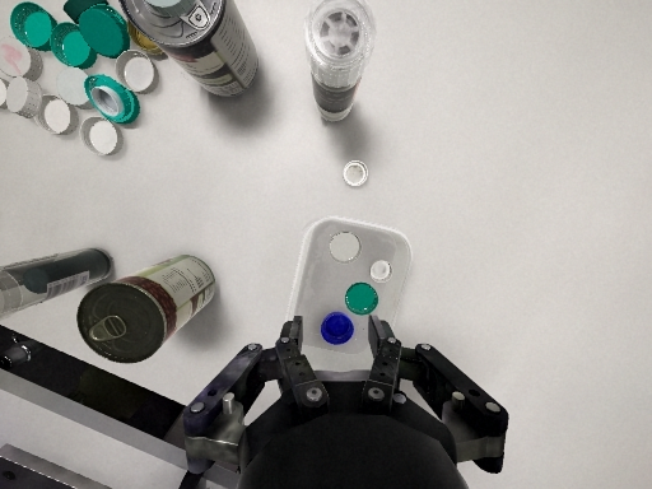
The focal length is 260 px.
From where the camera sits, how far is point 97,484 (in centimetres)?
36.6

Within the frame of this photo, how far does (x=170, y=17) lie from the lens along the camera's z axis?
19.2 cm

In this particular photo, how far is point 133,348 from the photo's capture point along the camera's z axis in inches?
9.27

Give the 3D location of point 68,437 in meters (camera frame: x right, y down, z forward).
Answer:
(-0.348, 0.261, 0.357)

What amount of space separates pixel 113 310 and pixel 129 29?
283 millimetres

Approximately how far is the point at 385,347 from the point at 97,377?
2.759ft

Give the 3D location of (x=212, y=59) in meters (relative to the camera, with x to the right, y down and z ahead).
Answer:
(-0.094, -0.153, 0.219)

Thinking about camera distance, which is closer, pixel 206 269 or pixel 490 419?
pixel 490 419

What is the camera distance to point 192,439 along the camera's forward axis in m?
0.106

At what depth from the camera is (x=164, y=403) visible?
546mm

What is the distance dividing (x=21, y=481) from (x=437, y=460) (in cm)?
57.8

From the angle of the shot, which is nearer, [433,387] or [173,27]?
[433,387]

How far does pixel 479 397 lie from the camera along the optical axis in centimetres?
11.7

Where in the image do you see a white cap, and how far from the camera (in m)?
[21,99], 0.274 m

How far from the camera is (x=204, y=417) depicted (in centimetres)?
10.7

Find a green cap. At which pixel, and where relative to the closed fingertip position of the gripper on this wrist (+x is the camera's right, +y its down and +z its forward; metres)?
[367, 296], offset (0.044, 0.001, 0.124)

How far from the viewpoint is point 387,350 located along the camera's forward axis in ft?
0.504

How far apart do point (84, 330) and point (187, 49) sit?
0.248m

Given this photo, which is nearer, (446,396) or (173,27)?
(446,396)
